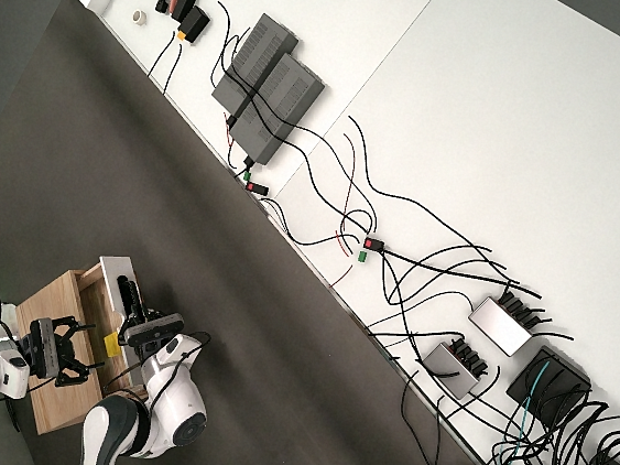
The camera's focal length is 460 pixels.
1. Find the distance between the hub at pixel (439, 365) and the camera.
Around 86.3 centimetres.
2. From the camera, how far is the black box at pixel (569, 372)?
72.4 centimetres from the camera.
3. The hub at pixel (439, 365) to the adapter at pixel (188, 29), how far?
It comes to 107.5 centimetres.
4. Which has the larger distance to the camera, the adapter at pixel (188, 29) or the grey metal box at pixel (281, 92)?
the adapter
